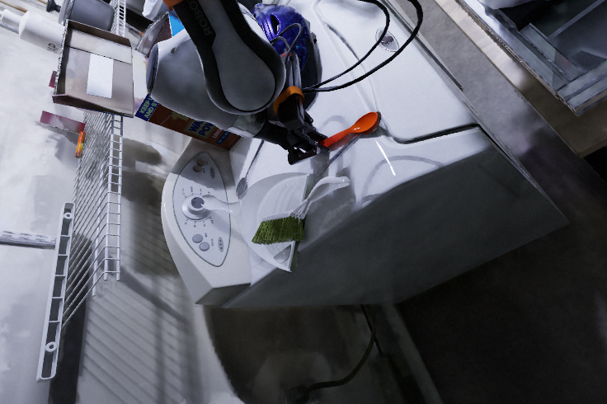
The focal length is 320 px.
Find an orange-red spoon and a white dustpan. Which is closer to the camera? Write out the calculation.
Orange-red spoon: at (368, 118), depth ≈ 61.0 cm
White dustpan: at (256, 200), depth ≈ 78.9 cm
Comparison: 61.0 < 78.9
Answer: orange-red spoon
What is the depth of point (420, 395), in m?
1.269
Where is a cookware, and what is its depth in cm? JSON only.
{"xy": [67, 4], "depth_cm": 102.2}
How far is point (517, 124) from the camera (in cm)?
124.4
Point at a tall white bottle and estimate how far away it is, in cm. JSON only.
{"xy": [36, 31], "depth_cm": 84.3}
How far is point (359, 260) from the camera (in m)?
0.798
